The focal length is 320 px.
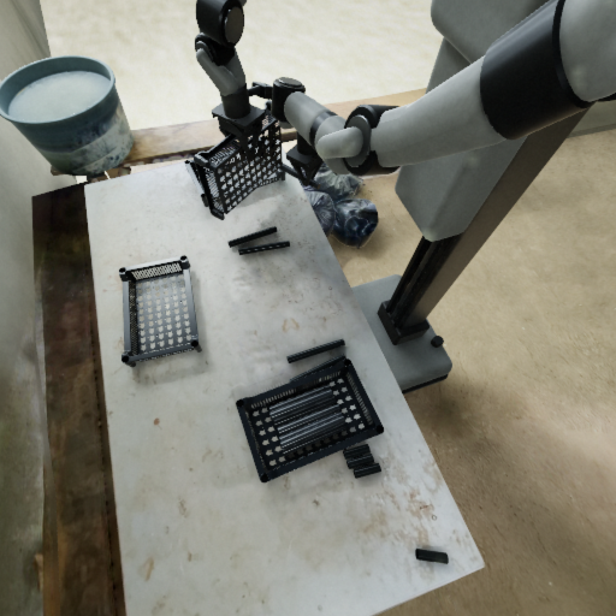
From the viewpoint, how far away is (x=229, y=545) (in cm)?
53.0

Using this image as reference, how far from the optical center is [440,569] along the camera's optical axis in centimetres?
52.6

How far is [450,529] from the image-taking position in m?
0.56

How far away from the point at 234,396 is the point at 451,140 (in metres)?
0.58

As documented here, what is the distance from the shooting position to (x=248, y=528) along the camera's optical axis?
545mm

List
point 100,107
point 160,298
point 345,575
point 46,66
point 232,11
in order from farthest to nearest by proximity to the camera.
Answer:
point 46,66 → point 100,107 → point 160,298 → point 232,11 → point 345,575

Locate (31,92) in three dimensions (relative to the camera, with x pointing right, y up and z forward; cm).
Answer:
(-97.9, 73.4, 117.4)

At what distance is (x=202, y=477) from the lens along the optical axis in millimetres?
587

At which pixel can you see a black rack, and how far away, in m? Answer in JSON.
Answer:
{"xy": [128, 279], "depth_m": 0.779}

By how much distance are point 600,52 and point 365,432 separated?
1.860 feet

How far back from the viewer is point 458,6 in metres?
0.44

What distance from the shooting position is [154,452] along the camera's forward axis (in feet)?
1.99

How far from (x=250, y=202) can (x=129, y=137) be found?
2.264ft

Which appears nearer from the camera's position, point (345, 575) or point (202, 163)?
point (345, 575)

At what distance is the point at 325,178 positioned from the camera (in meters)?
1.73

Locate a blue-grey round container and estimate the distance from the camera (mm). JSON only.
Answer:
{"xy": [65, 113], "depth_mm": 1111}

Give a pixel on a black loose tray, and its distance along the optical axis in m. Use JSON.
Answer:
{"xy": [284, 465], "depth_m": 0.587}

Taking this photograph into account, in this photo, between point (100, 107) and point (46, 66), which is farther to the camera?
point (46, 66)

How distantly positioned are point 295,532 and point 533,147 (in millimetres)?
795

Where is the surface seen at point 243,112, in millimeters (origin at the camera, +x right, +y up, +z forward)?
(-139, 388, 703)

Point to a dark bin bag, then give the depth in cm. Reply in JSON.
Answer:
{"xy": [361, 225], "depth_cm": 164.1}
